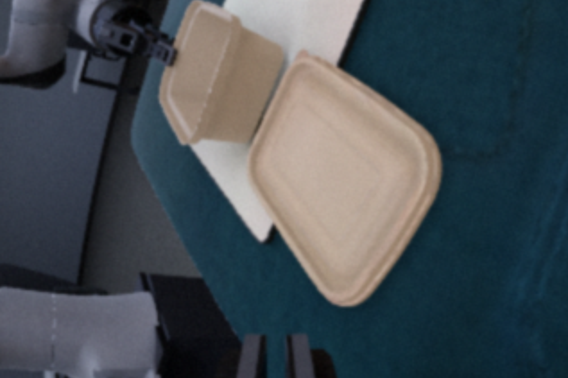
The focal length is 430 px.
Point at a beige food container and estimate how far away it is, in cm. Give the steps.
Pixel: (235, 97)
Edges: (191, 144), (240, 21)
Apparent size = √((240 − 191)² + (144 − 21)²) = 132 px
Physical size ≈ 11.0 cm
Depth = focal length × physical size ÷ apparent size = 430 × 11.0 ÷ 132 = 35.8 cm
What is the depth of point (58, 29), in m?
0.551
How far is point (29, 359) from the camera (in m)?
0.454
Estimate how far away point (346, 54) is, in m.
0.297
